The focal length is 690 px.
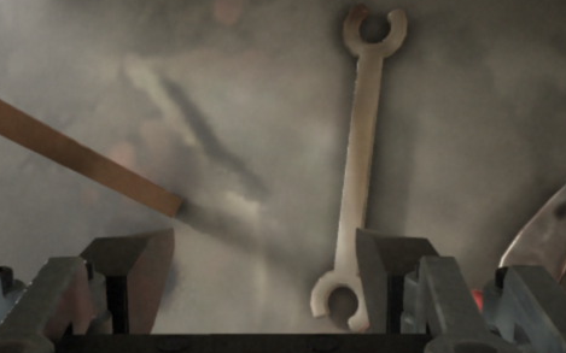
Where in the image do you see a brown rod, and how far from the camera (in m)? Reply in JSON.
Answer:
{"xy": [33, 135], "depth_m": 0.308}

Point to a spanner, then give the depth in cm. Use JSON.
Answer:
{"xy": [348, 246], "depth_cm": 38.0}

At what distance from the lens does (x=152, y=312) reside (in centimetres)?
15.3

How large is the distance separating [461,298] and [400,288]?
0.04 meters

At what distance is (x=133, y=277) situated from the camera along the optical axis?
132 millimetres

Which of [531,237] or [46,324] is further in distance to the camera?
[531,237]

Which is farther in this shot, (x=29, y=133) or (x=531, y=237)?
(x=531, y=237)

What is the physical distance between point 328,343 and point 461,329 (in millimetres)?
19

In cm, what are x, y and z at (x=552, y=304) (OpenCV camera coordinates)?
(3.5, 1.7, 9.0)

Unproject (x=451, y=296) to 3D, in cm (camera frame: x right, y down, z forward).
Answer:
(2.3, 1.6, 9.2)

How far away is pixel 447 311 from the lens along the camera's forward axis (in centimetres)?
8.7

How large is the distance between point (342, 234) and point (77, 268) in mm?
284

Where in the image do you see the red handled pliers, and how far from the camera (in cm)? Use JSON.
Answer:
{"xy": [556, 241], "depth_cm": 33.6}

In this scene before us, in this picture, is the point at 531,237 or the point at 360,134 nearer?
the point at 531,237

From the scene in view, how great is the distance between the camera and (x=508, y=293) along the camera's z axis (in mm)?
106

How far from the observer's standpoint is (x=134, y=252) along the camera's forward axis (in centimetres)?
14.1

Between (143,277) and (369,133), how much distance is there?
0.26 m

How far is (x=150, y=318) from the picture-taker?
0.493ft

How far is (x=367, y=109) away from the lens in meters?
0.38

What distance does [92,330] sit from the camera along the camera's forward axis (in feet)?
0.39
